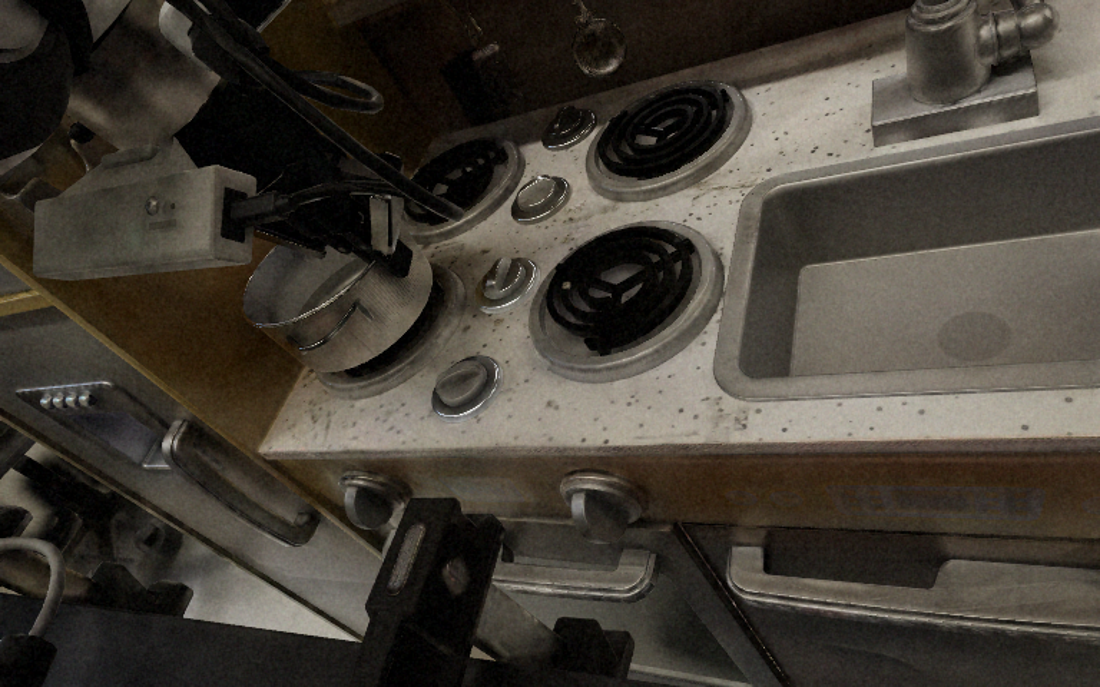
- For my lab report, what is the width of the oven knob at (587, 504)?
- 4.3 centimetres.
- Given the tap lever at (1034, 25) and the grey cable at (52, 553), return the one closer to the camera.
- The grey cable.
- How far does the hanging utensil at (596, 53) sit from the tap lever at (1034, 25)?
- 30.1 centimetres.
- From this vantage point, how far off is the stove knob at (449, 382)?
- 50.6 centimetres.
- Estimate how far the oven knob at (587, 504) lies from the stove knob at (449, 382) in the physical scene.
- 12.3 centimetres.
